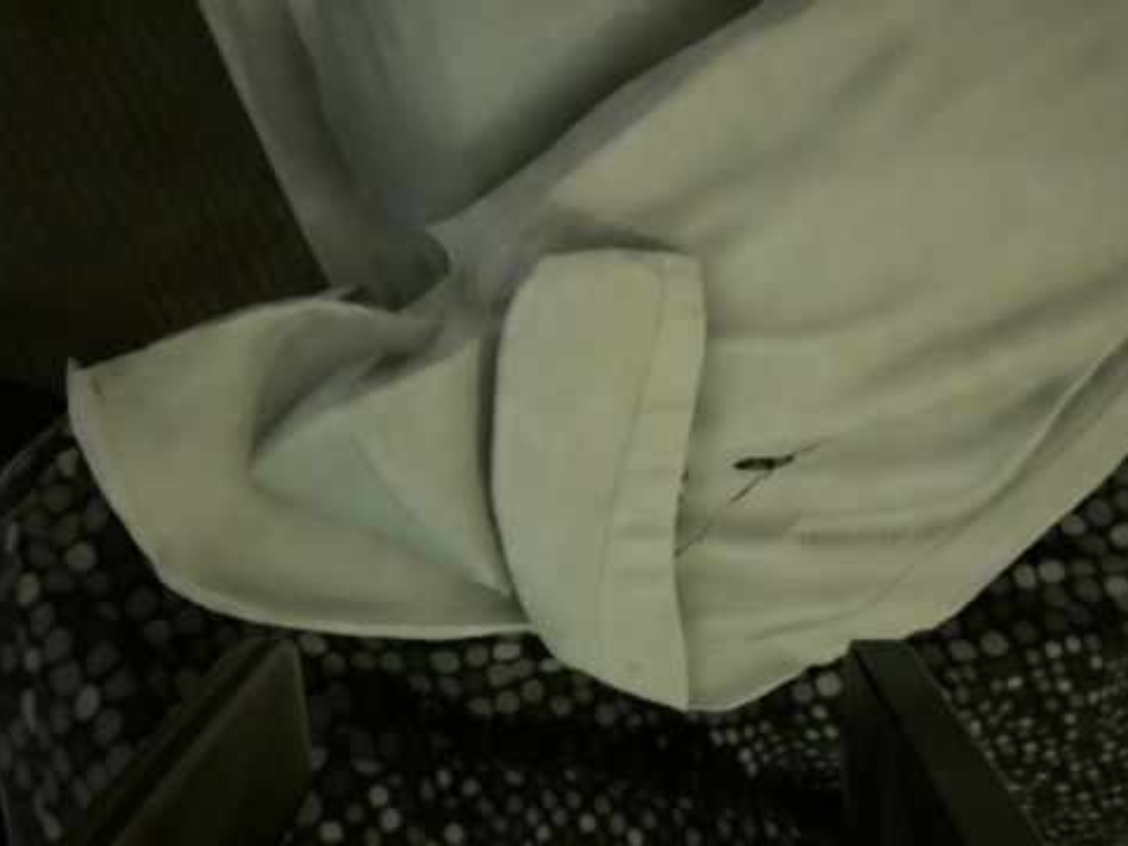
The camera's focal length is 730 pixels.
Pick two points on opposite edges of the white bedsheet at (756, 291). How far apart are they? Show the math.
True size: about 18.9 cm
Edges: (644, 73), (929, 629)
Size in the image = sqrt((929 - 644)^2 + (629 - 73)^2) = 625 px
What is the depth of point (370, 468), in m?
0.192
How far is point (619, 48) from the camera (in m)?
0.213
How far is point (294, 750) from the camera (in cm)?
8.3
